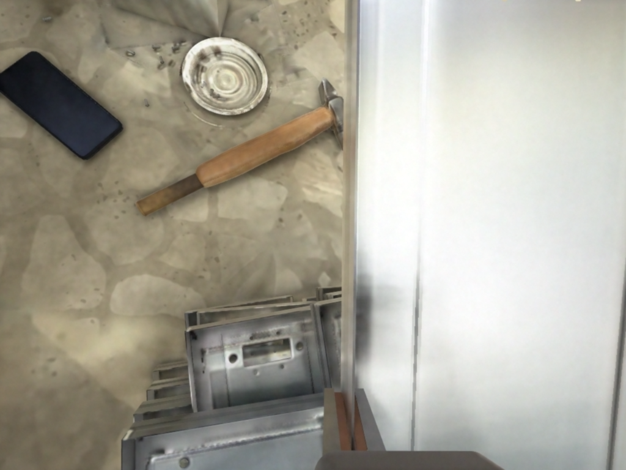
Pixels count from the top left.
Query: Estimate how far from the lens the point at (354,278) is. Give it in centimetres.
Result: It's roughly 9.8 cm from the lens.
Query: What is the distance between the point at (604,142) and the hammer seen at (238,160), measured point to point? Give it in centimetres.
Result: Looks like 40.3 cm.
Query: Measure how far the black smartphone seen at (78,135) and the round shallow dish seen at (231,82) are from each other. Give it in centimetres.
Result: roughly 22.8 cm
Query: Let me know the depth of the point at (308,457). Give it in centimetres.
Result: Maybe 28.9 cm.
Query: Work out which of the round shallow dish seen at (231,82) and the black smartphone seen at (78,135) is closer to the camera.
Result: That's the black smartphone.
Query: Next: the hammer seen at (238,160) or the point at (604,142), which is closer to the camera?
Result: Should be the point at (604,142).
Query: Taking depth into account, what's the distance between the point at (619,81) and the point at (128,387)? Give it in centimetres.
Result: Somewhere around 52.9 cm.
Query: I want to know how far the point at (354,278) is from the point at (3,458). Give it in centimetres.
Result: About 53.3 cm apart.
